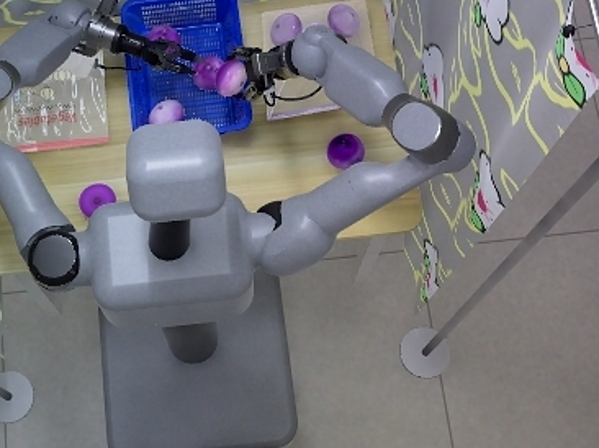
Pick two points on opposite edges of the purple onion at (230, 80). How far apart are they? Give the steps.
Actual size ≈ 7.5 cm
Endpoints: (230, 60), (230, 96)
Size in pixels = 96 - 60 = 36 px
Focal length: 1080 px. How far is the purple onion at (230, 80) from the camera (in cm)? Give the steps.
Depth = focal length * actual size / size in pixels = 1080 * 7.5 / 36 = 225.0 cm
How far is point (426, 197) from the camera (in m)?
2.336
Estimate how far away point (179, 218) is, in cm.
162.4
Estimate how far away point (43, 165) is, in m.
2.424
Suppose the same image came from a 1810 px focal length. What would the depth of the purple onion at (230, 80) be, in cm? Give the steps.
Depth = focal length * actual size / size in pixels = 1810 * 7.5 / 36 = 377.1 cm
